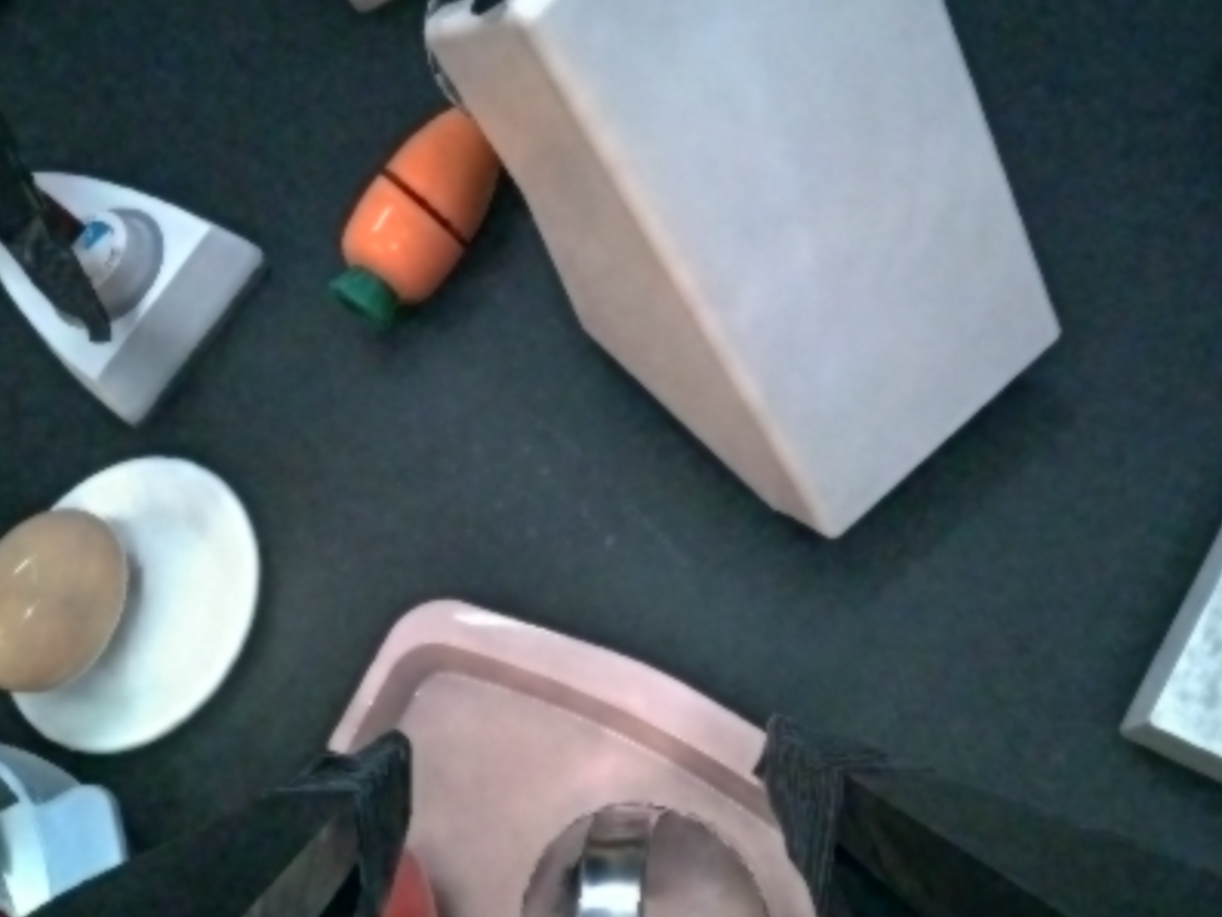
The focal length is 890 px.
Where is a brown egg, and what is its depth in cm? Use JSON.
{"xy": [53, 570], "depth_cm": 26.7}
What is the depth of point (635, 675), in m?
0.235
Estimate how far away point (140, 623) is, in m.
0.297
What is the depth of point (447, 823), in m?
0.249
